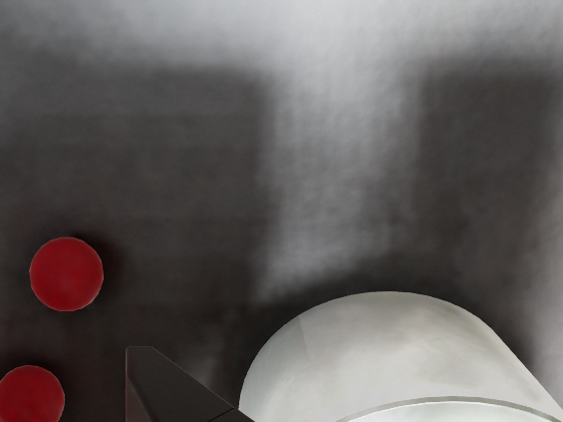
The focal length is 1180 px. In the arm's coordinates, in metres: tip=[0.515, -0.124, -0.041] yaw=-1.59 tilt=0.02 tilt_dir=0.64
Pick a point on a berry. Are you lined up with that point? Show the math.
Berry: pixel (22, 393)
Where the gripper would land: (65, 282)
Error right in the image ≈ -0.009 m
Error up in the image ≈ -0.023 m
Image right, in the arm's axes = (cos(yaw), sin(yaw)) = (cos(-1.59), sin(-1.59)) = (-0.019, -1.000)
Image up, in the arm's axes = (-sin(yaw), cos(yaw)) = (1.000, -0.019)
Move = error right × image right + error up × image up = -0.009 × (-0.019, -1.000) + (-0.023) × (1.000, -0.019) = (-0.023, 0.009) m
New position = tip + move = (0.515, -0.124) + (-0.023, 0.009) = (0.492, -0.115) m
Distance to move = √((-0.023)² + 0.009²) = 0.025 m
Lined up (within 0.02 m)? 0.025 ≥ 0.02, so no
